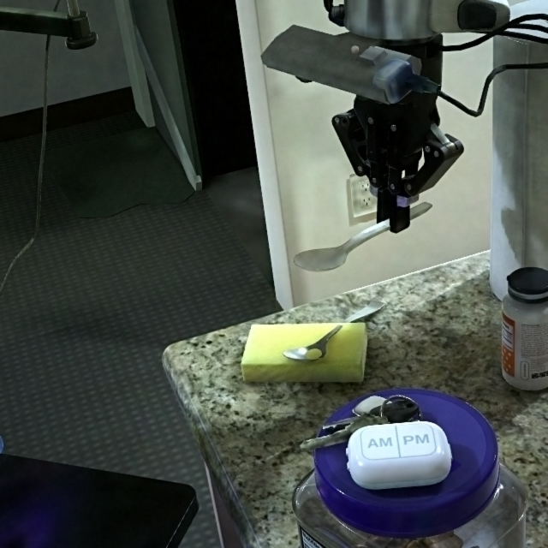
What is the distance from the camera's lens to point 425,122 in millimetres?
871

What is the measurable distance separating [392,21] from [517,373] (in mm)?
335

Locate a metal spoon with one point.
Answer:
(296, 355)

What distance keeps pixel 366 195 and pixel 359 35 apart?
5.394 feet

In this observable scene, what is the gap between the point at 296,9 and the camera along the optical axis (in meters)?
2.222

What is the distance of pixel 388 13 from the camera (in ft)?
2.692

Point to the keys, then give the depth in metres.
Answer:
(396, 410), 0.667 metres

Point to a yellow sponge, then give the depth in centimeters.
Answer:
[348,366], 98.5 centimeters

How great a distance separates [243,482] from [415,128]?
330 millimetres

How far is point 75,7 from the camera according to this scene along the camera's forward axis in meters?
1.267

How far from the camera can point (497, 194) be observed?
1.029 metres

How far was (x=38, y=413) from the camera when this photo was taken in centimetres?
260.1

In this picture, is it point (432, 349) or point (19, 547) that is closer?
point (432, 349)

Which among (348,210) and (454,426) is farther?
(348,210)

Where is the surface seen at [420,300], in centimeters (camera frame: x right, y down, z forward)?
(15.2, 2.8, 109.7)

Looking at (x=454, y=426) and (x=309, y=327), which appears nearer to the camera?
(x=454, y=426)

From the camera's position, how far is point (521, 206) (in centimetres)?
99.8

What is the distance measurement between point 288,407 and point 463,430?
331 mm

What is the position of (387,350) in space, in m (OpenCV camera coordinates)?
(0.110, 0.075, 1.031)

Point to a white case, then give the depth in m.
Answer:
(372, 464), 0.614 m

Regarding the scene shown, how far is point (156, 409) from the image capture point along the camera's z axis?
2.562 meters
